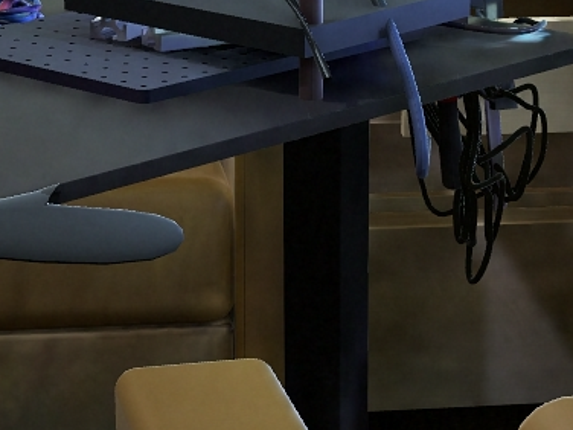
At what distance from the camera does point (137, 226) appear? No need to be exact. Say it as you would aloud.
five feet

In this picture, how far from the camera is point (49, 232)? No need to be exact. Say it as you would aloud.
five feet

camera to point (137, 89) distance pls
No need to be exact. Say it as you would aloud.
seven feet

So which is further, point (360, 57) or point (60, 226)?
point (360, 57)

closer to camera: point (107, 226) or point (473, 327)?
point (107, 226)

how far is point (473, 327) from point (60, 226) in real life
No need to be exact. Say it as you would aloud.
five feet

